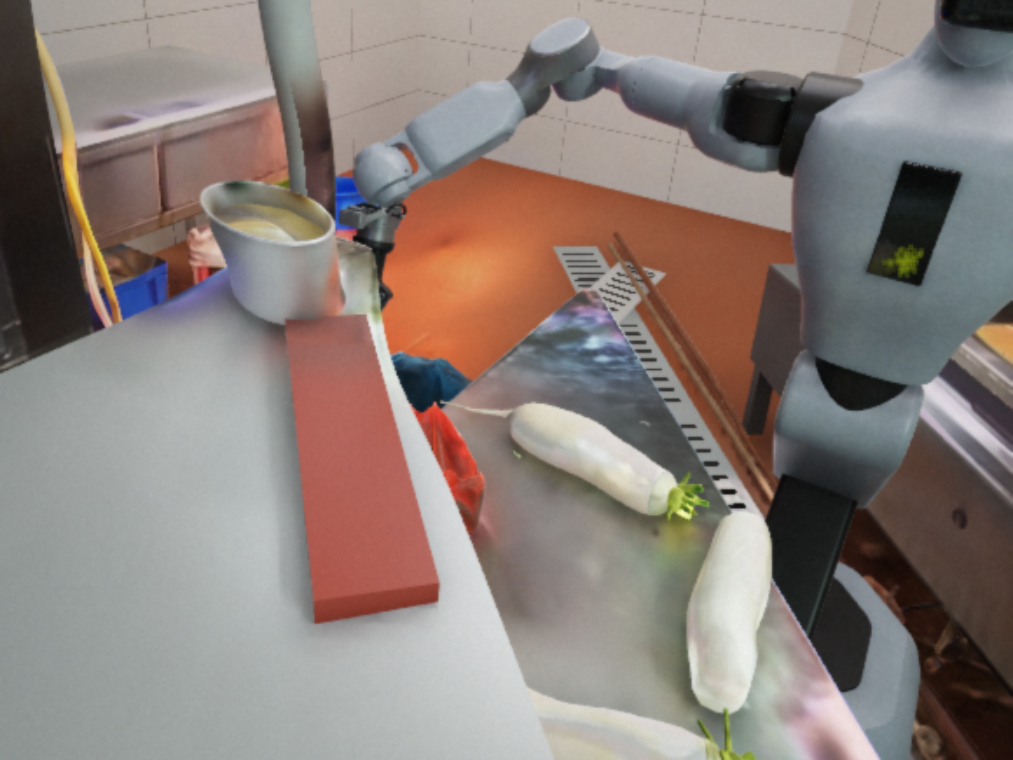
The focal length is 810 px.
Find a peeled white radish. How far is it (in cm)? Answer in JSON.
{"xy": [741, 586], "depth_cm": 81.2}
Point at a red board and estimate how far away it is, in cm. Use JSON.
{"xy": [327, 378], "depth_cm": 51.8}
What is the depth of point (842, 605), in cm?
150.0
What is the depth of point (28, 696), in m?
0.331
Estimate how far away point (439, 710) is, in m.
0.334
